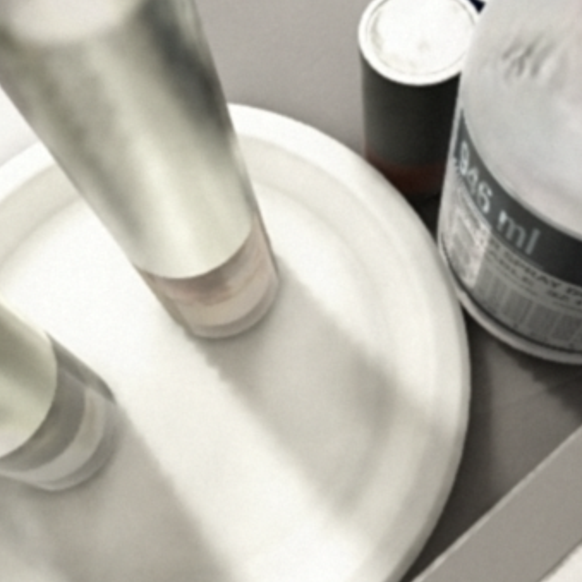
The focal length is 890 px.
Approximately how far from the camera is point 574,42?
0.212 metres

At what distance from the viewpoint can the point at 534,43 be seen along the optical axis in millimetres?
220

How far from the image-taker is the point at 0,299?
0.247m

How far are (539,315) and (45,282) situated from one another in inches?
7.82

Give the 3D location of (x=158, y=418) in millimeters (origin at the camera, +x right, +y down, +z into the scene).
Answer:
(-52, 49, 347)

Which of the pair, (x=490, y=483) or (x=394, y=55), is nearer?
(x=394, y=55)

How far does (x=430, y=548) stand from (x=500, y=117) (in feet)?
0.546

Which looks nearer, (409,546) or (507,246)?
(507,246)

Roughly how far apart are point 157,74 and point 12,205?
0.202 m

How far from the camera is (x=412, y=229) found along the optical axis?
34.4 cm

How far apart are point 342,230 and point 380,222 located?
1.9 cm

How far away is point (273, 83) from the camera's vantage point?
1.292 ft

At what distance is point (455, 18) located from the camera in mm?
292

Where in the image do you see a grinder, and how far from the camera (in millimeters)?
[86,440], 316 millimeters

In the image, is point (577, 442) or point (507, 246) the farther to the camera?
point (507, 246)

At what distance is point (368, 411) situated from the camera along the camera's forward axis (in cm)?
34.1

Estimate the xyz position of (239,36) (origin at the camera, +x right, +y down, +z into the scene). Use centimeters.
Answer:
(-2.4, -11.8, 40.4)

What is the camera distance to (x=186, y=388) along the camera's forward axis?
35.0cm
